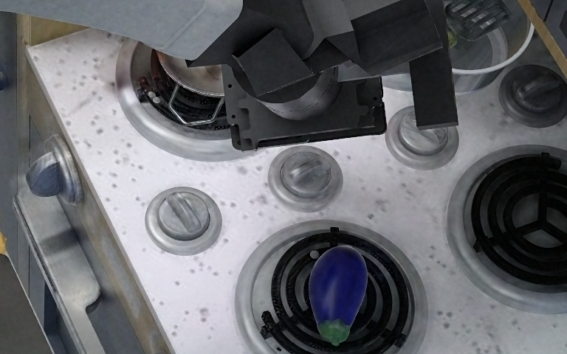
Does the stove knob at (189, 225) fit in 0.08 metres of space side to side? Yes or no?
yes

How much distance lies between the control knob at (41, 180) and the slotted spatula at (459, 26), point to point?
approximately 0.3 metres

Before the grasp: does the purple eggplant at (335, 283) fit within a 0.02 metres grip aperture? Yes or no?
no

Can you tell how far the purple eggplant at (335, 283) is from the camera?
approximately 1.4 metres

